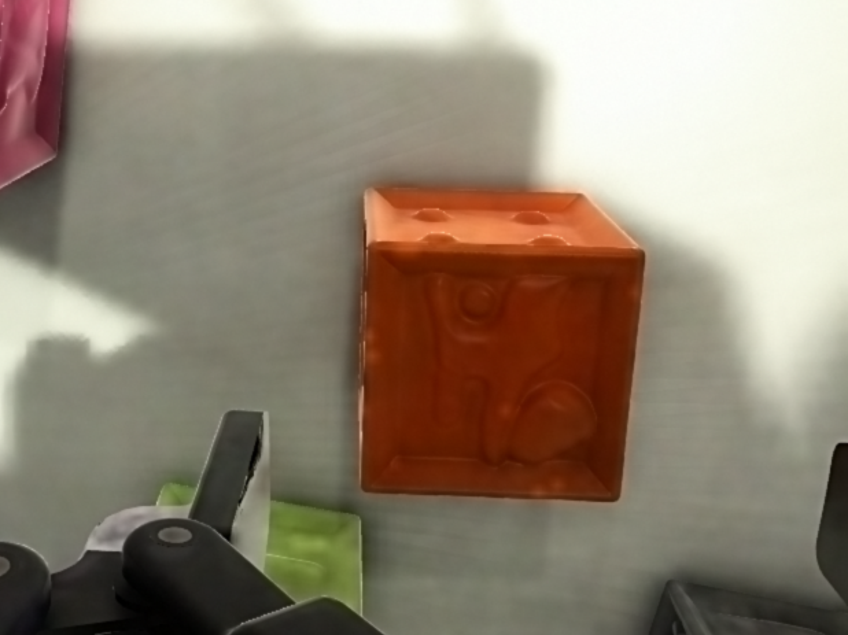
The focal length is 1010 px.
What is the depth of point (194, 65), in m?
0.240
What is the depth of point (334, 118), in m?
0.242
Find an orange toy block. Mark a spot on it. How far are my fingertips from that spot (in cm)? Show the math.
Where the fingertips would meet: pixel (531, 445), depth ≈ 16.9 cm
Orange toy block: pixel (453, 313), depth ≈ 20.1 cm
Forward = object depth - fingertip depth = 20.1 - 16.9 = 3.2 cm
Right of the fingertips ≈ -0.9 cm
Down from the fingertips ≈ -2.1 cm
Total distance = √(forward² + right² + down²) = √(3.2² + (-0.9)² + (-2.1)²) = 3.9 cm
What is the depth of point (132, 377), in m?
0.263
